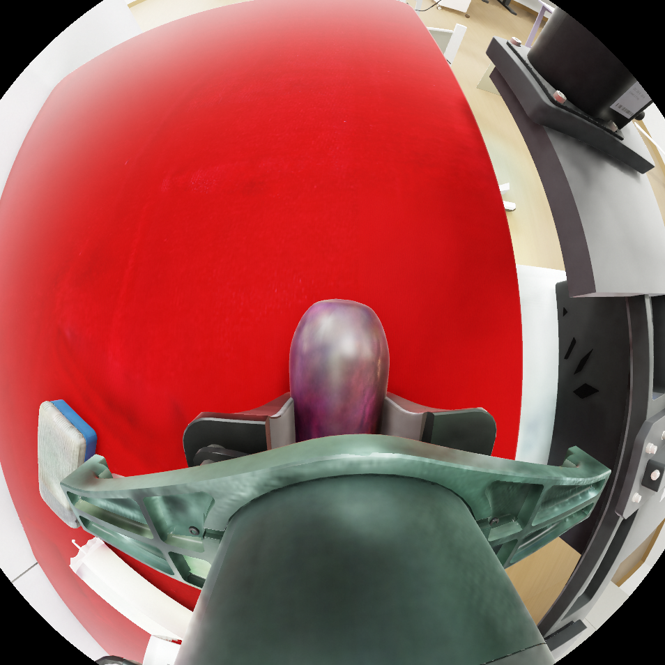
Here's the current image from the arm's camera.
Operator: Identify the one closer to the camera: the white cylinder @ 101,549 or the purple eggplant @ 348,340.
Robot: The purple eggplant is closer to the camera.
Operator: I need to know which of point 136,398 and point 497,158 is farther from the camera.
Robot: That would be point 497,158.
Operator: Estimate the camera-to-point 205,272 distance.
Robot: It's 15.4cm away.
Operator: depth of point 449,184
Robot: 16.1cm from the camera.
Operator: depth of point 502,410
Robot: Close to 15.8cm.
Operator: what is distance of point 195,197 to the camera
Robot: Close to 15.5cm.
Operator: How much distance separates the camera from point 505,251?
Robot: Its depth is about 16.1cm.
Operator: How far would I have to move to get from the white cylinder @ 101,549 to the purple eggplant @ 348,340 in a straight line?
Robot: 28.2cm
